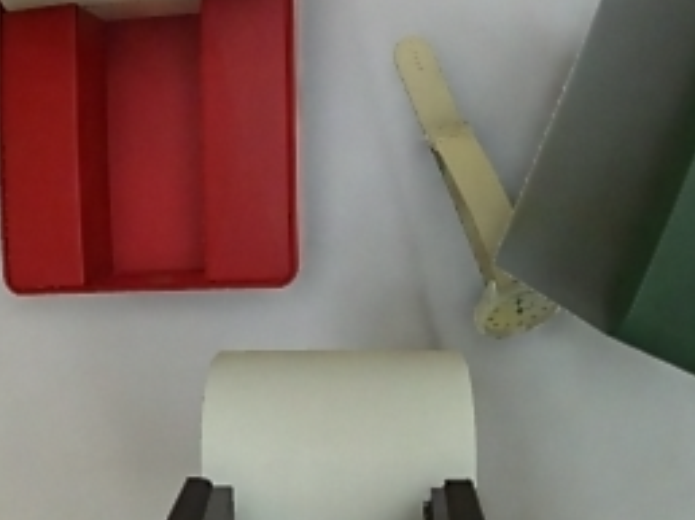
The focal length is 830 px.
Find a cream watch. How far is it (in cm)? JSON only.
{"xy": [480, 189], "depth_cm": 26.7}
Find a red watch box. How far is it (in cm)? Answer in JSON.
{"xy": [138, 52], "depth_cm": 28.0}
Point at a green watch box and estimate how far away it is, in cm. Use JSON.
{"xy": [658, 119], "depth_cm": 16.5}
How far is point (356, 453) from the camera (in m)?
0.12
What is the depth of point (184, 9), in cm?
27.0
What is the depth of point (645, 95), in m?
0.18
